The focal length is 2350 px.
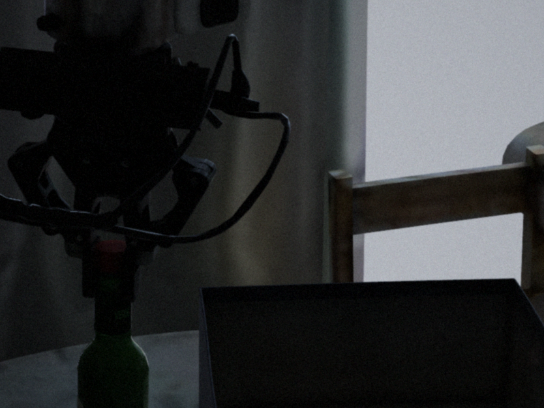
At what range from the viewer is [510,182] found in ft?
9.492

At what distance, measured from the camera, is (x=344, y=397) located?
78.85 inches

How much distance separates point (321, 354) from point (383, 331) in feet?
0.182

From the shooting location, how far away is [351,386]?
2.000 m

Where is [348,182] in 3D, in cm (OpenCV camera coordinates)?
(9.2, -2.5, 281.0)

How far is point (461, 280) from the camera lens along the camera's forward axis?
1.971 m

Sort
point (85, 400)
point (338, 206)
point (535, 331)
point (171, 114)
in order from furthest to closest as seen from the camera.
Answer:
point (338, 206), point (535, 331), point (85, 400), point (171, 114)

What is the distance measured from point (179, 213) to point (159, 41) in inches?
4.72

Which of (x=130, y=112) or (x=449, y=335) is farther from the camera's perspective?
(x=449, y=335)

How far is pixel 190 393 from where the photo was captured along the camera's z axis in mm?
2022

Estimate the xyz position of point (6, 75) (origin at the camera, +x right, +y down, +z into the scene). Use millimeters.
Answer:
(-159, -77, 1407)

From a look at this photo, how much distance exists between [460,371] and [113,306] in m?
0.536

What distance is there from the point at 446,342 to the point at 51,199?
546 millimetres

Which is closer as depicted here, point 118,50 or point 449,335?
point 118,50

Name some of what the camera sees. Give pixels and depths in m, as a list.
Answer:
- green bottle (100,398): 1.559 m

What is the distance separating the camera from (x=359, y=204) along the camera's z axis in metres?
2.839

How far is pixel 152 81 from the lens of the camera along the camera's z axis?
1.395m

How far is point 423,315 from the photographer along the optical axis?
1.980m
